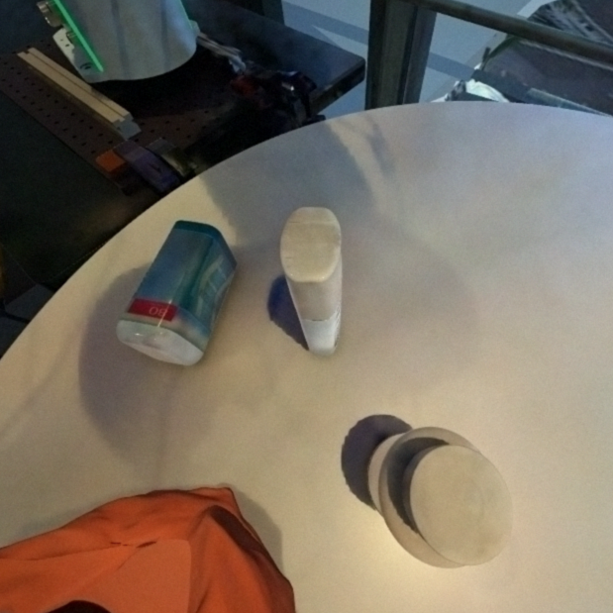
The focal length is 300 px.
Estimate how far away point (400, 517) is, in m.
0.13
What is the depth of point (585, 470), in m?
0.20
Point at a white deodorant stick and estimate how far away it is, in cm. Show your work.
Position in the image: (317, 341)
Endpoints: (304, 334), (340, 322)
Size in the image = sqrt((340 - 304)**2 + (334 - 322)**2) = 38 px
Actual size ~ 2.7 cm
Distance = focal length * actual size / size in the image = 300 * 2.7 / 38 = 21.3 cm
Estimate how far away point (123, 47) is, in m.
0.37
